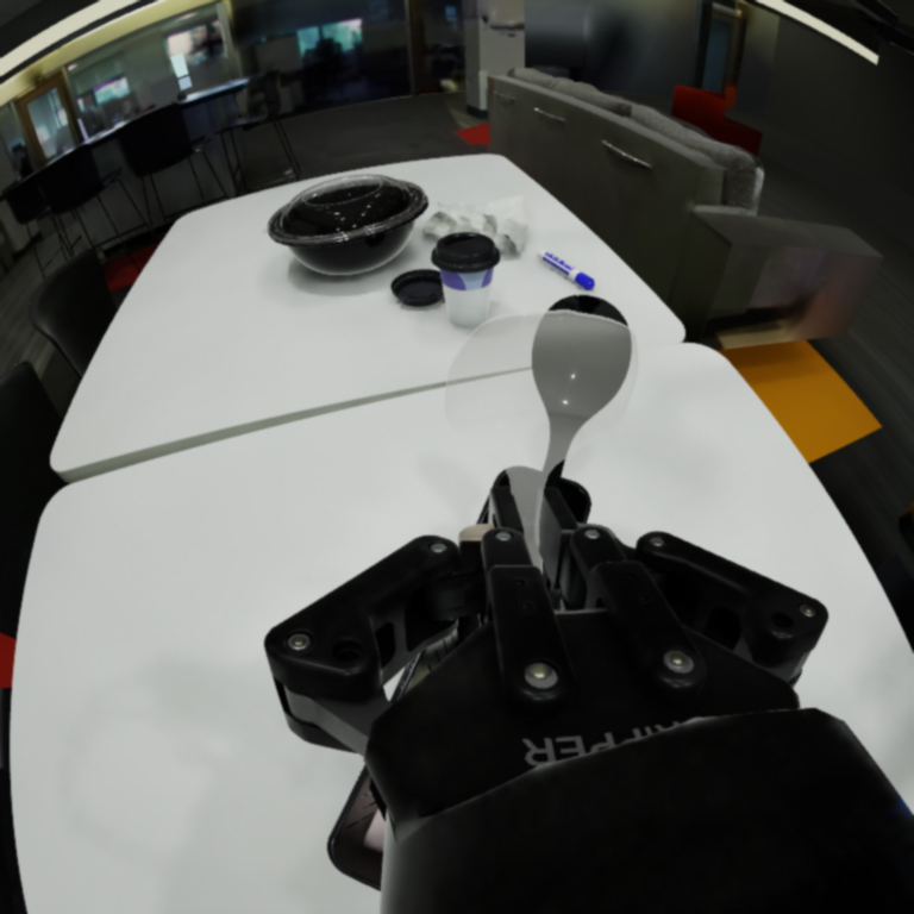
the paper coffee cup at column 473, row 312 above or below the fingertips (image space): above
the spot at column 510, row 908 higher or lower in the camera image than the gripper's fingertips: lower
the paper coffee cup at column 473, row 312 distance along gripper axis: 42.2 cm
